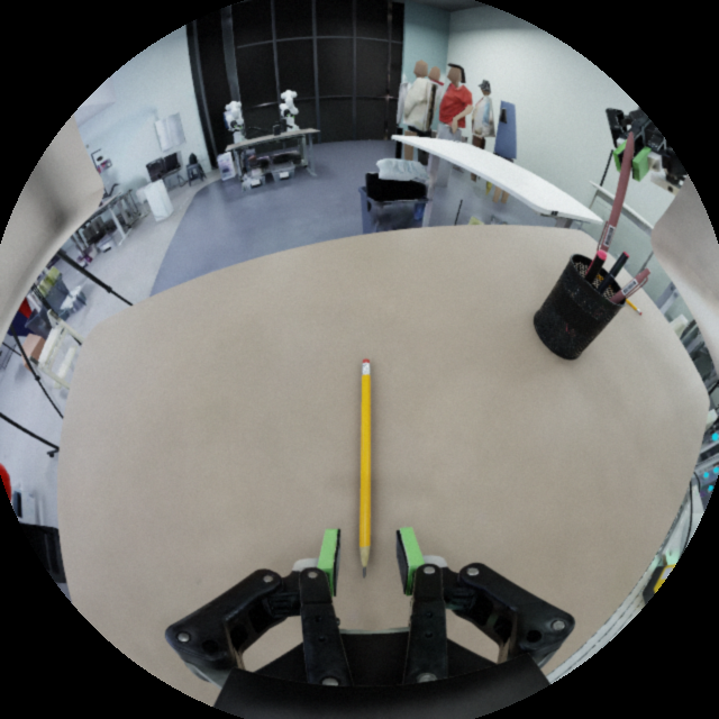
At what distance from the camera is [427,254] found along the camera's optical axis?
1.120 ft

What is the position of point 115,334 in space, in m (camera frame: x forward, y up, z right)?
(0.266, 0.038, -0.365)

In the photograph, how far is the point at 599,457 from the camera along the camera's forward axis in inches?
6.96

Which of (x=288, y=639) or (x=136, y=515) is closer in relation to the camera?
(x=288, y=639)

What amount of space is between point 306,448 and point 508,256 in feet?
1.329

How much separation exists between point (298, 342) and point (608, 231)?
337 mm

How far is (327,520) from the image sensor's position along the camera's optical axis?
6.51 inches

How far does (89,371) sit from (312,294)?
1.163ft

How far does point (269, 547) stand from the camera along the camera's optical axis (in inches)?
5.94

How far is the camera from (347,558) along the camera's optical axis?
14.9 cm

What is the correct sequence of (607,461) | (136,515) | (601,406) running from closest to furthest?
(136,515) < (607,461) < (601,406)

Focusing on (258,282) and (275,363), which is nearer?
(275,363)

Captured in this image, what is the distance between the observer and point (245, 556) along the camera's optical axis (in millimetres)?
145

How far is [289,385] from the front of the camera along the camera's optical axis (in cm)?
22.7

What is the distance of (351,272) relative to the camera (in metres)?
0.315

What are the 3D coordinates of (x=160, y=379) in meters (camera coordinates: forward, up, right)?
(0.228, -0.022, -0.220)

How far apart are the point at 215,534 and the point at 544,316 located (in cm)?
39.6
